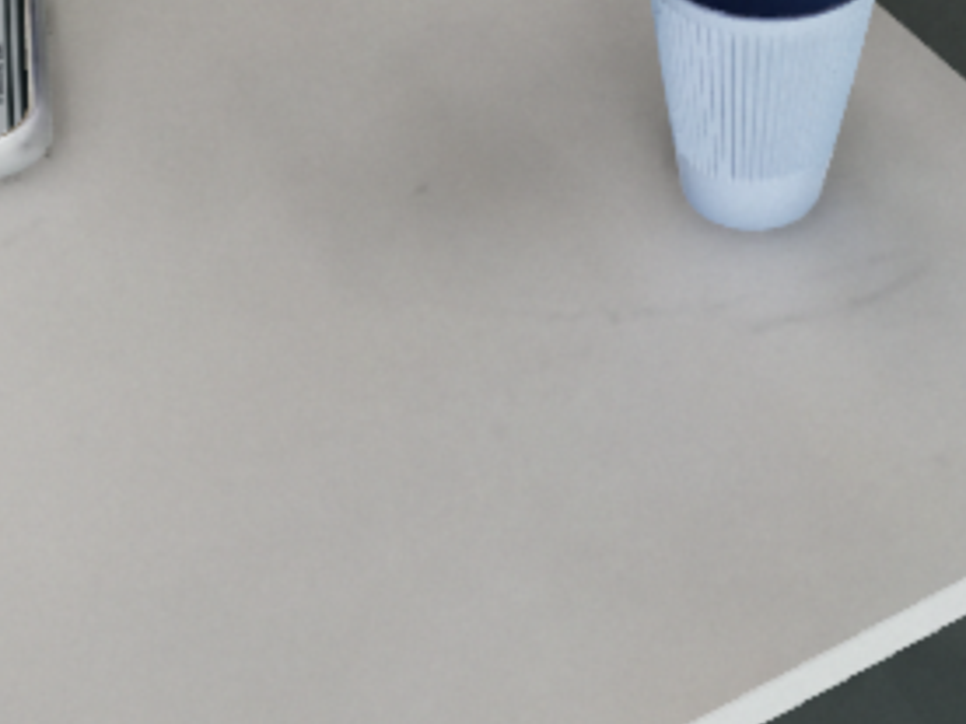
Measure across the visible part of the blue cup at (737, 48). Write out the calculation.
Actual size: about 7.2 cm
Opposite edges: (654, 28), (853, 78)
Size in pixels = sqrt((853 - 654)^2 + (78 - 28)^2) = 205 px
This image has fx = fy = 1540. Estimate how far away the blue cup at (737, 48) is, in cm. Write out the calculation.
Depth = focal length * actual size / size in pixels = 1540 * 7.2 / 205 = 54.1 cm
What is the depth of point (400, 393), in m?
0.547
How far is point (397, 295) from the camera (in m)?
0.577
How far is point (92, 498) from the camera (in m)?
0.520
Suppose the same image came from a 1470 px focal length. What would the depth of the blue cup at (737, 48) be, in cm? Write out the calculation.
Depth = focal length * actual size / size in pixels = 1470 * 7.2 / 205 = 51.6 cm
